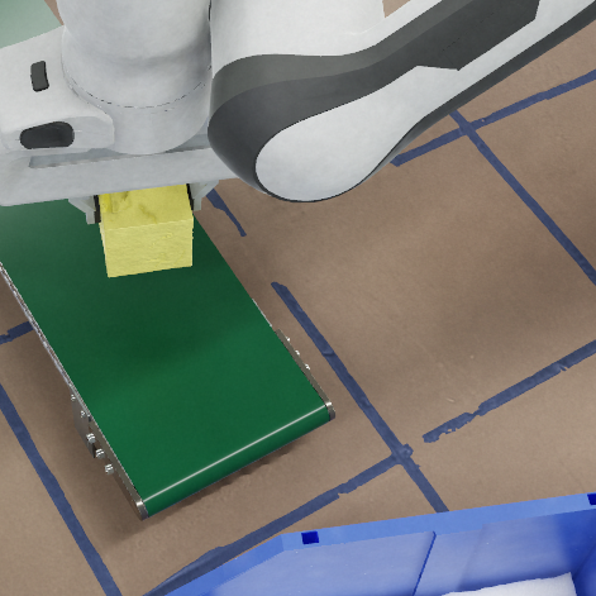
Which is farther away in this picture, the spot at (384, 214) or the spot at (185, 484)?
the spot at (384, 214)

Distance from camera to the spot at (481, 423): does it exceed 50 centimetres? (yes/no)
yes

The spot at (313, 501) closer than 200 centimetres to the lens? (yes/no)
yes

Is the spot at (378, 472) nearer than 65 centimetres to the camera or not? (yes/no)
no

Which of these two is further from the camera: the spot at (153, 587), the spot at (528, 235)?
the spot at (528, 235)

